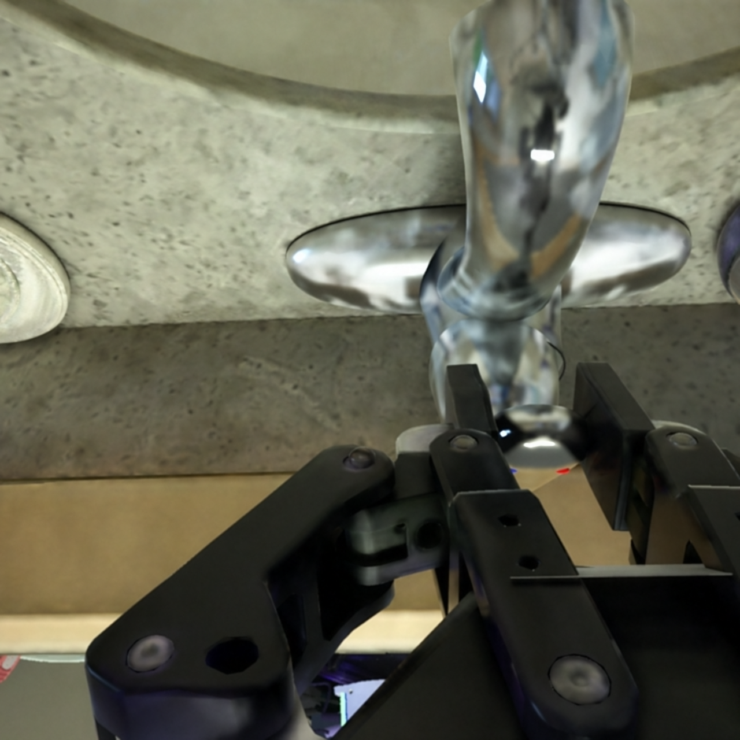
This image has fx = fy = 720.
Prompt: Is the spot at (465, 282) more than 20 in from where the picture was taken?
Response: nope

Prompt: Give me the depth of the spot at (568, 155).
Response: 6.2 in

Prompt: how far away is the spot at (208, 369) from the camera in this shot
Response: 12.8 in

Prompt: is the spot at (300, 708) closer than 2 in to the camera
Response: nope

Prompt: What's the camera depth reading for the spot at (363, 211)?
Response: 11.0 in

Prompt: Depth estimate for the spot at (291, 258), please.
Response: 11.5 in

